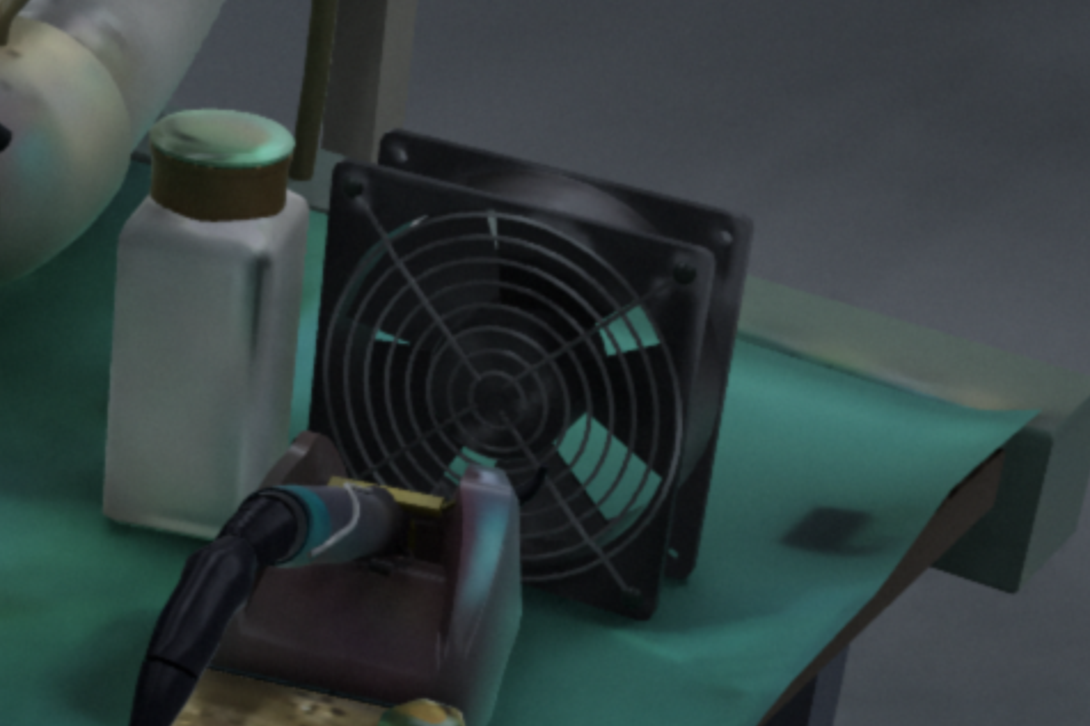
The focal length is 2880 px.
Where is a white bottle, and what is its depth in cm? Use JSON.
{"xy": [168, 463], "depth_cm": 91.5}
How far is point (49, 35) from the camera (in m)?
0.978
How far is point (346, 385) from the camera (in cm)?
91.5
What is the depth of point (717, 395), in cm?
88.9
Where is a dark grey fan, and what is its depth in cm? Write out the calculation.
Position in the image: (548, 367)
Endpoints: (318, 324), (720, 424)
Apparent span = sqrt((720 - 318)^2 + (424 - 324)^2) = 414 px
Actual span ≈ 12.9 cm
Depth = focal length * actual span / apparent span = 2880 * 12.9 / 414 = 89.7 cm
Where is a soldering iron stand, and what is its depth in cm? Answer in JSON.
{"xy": [459, 608], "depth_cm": 78.6}
